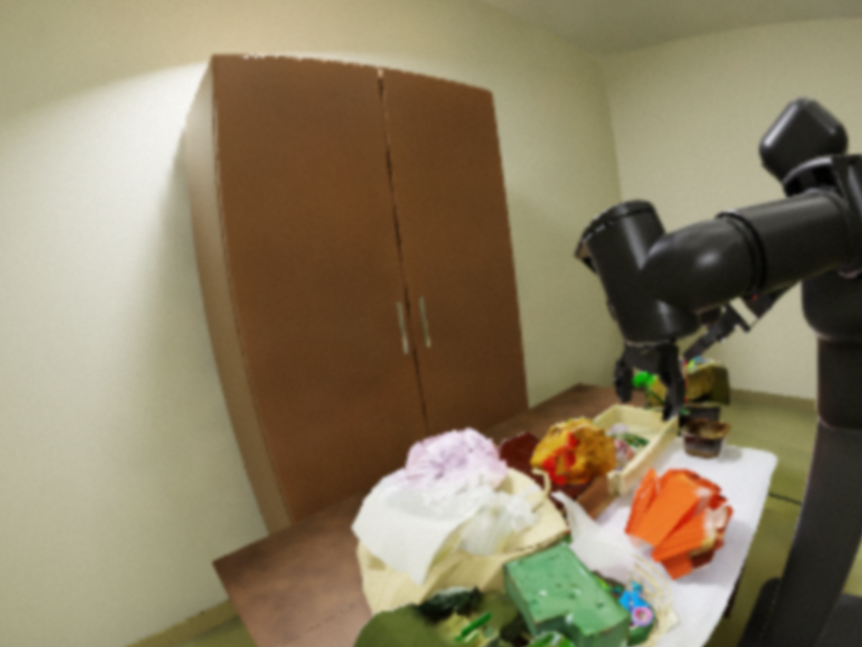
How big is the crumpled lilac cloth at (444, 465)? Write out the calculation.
Actual size ≈ 17.4 cm
Edge pixels: (407, 475), (496, 453)
Size in the image = √((496 - 407)² + (475 - 453)²) = 92 px
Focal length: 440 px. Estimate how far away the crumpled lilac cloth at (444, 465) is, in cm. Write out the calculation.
Distance = focal length × actual size / size in the image = 440 × 17.4 / 92 = 83.2 cm
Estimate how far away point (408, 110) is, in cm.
114.3
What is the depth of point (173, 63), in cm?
93.0
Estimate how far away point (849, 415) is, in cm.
50.3
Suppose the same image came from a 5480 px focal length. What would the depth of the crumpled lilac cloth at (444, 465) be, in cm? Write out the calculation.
Distance = focal length × actual size / size in the image = 5480 × 17.4 / 92 = 1036.4 cm
